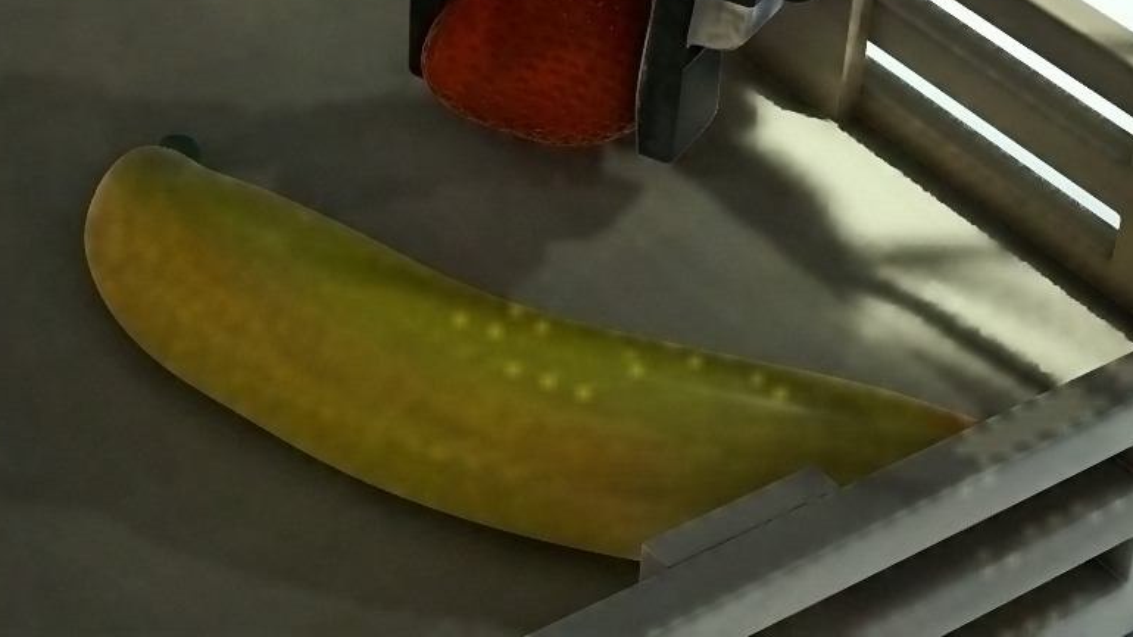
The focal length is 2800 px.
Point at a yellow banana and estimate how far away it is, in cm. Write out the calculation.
Position in the image: (292, 324)
Opposite edges: (462, 517), (536, 310)
Size in pixels = sqrt((536 - 462)^2 + (517 - 310)^2) = 220 px
Real size ≈ 3.5 cm
Distance = focal length * real size / size in pixels = 2800 * 3.5 / 220 = 44.5 cm
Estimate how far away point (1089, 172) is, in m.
0.509
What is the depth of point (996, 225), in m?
0.530
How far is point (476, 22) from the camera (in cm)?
51.2
